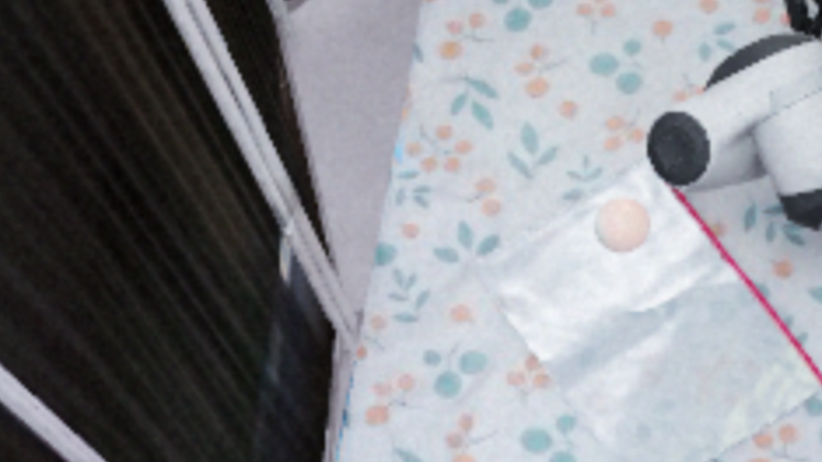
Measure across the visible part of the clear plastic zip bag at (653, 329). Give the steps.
Real size ≈ 33.8 cm
Edge pixels: (566, 207), (734, 444)
Size in pixels = sqrt((734 - 566)^2 + (444 - 207)^2) = 291 px
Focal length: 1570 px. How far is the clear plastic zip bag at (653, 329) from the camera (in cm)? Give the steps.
Depth = focal length * real size / size in pixels = 1570 * 33.8 / 291 = 182.4 cm
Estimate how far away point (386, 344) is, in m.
1.781
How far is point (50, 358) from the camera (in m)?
1.401
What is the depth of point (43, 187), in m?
1.378
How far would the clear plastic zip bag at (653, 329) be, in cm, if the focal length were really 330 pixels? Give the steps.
Depth = focal length * real size / size in pixels = 330 * 33.8 / 291 = 38.3 cm
